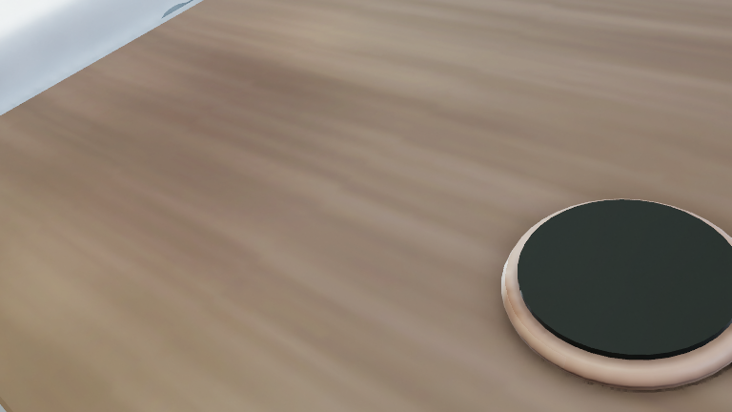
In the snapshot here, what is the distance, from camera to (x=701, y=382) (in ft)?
0.39

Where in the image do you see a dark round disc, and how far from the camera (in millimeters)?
[619, 316], 126 millimeters

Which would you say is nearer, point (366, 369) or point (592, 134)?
point (366, 369)

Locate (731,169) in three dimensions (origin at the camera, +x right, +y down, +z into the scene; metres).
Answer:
(0.083, -0.008, 0.158)

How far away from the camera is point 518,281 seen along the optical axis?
139mm

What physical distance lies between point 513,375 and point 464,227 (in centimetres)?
4.2

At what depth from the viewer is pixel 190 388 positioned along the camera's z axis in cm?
14.2

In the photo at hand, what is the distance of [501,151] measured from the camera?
0.18 metres

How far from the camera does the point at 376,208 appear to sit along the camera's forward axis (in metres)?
0.17

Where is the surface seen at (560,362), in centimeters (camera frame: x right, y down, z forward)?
(3.5, 2.8, 12.5)

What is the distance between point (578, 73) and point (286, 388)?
124 mm

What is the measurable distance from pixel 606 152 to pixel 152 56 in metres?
0.18

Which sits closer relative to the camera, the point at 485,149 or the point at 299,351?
the point at 299,351

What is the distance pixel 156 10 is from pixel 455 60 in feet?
0.50

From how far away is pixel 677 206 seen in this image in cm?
15.3

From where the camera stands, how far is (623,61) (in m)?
0.20

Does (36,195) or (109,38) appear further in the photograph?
(109,38)

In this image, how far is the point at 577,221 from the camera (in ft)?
0.48
